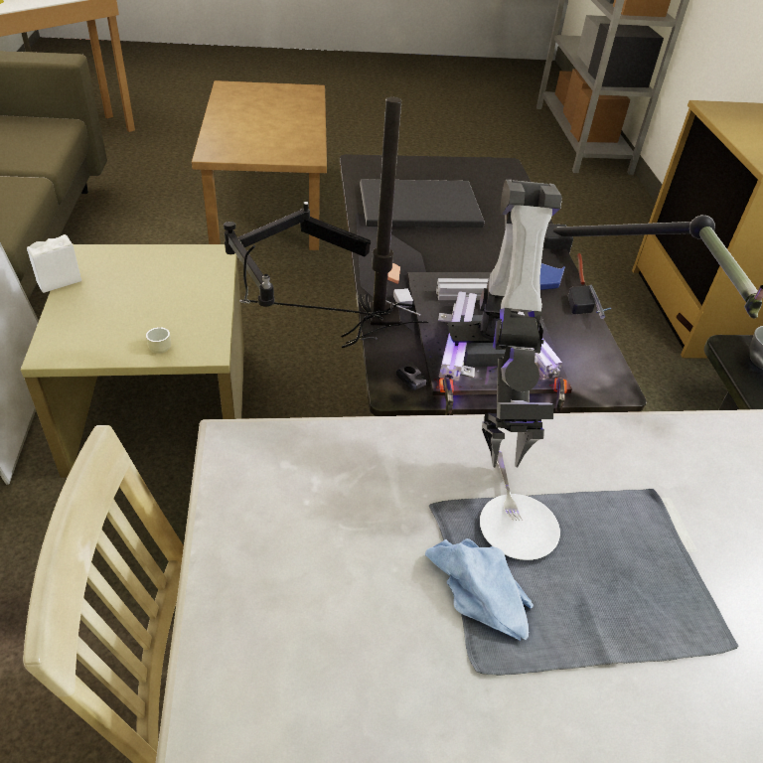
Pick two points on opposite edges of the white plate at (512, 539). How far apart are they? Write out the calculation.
Actual size ≈ 13.9 cm
Opposite edges: (482, 508), (556, 545)
Size in pixels = √((556 − 482)² + (545 − 508)²) = 83 px
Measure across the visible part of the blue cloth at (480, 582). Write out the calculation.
Actual size ≈ 15.9 cm
Opposite edges: (458, 543), (510, 635)
Size in pixels = √((510 − 458)² + (635 − 543)²) = 106 px
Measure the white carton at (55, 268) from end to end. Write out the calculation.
Actual size ≈ 14.4 cm
Opposite edges: (47, 239), (61, 286)
Size in pixels = √((61 − 47)² + (286 − 239)²) = 49 px
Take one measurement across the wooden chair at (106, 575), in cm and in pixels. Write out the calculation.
Actual size ≈ 43.6 cm
Opposite edges: (87, 722), (123, 446)
Size in pixels = √((123 − 87)² + (722 − 446)²) = 278 px
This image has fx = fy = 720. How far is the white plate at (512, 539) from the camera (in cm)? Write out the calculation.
Depth = focal length × actual size / size in pixels = 720 × 13.9 / 83 = 120.6 cm
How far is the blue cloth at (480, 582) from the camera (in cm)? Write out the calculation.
Depth = focal length × actual size / size in pixels = 720 × 15.9 / 106 = 108.0 cm
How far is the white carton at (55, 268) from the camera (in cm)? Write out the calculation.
Depth = focal length × actual size / size in pixels = 720 × 14.4 / 49 = 211.6 cm
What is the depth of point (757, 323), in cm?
277.8
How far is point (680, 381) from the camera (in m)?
2.770
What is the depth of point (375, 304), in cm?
170.8
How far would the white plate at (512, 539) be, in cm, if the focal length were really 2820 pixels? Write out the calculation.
Depth = focal length × actual size / size in pixels = 2820 × 13.9 / 83 = 472.3 cm
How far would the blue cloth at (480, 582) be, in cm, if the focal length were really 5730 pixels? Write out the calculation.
Depth = focal length × actual size / size in pixels = 5730 × 15.9 / 106 = 859.5 cm
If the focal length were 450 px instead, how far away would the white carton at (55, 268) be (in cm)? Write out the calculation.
Depth = focal length × actual size / size in pixels = 450 × 14.4 / 49 = 132.2 cm
